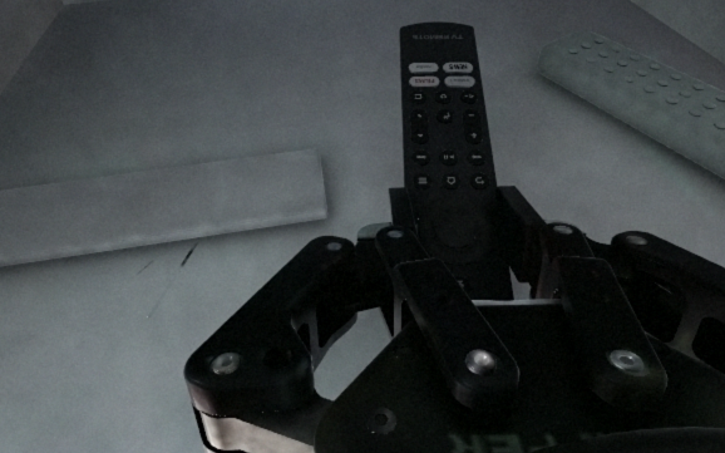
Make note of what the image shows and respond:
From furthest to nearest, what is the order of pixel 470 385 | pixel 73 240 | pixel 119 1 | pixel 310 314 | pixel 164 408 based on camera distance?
1. pixel 119 1
2. pixel 73 240
3. pixel 164 408
4. pixel 310 314
5. pixel 470 385

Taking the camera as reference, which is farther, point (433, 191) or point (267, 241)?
point (267, 241)

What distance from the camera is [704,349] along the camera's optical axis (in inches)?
4.15

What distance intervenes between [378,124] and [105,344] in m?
0.184

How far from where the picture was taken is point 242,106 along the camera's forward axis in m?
0.286

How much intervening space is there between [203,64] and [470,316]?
0.315 metres

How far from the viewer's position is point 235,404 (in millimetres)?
78

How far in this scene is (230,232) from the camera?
21.3 cm

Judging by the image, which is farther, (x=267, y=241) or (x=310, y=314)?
(x=267, y=241)

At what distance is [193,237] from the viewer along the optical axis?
0.209 meters

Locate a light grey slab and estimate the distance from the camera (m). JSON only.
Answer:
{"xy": [181, 193], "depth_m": 0.220}

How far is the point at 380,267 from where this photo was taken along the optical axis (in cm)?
12.1

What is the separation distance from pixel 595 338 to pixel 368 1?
38.8 centimetres

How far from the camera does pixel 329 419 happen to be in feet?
0.236

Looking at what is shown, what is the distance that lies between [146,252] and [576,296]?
7.55 inches

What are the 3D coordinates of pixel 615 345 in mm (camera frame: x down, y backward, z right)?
(21, -75, 45)

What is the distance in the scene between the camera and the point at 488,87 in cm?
28.7

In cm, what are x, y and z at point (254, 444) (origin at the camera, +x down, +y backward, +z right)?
(4.1, -8.1, -2.0)
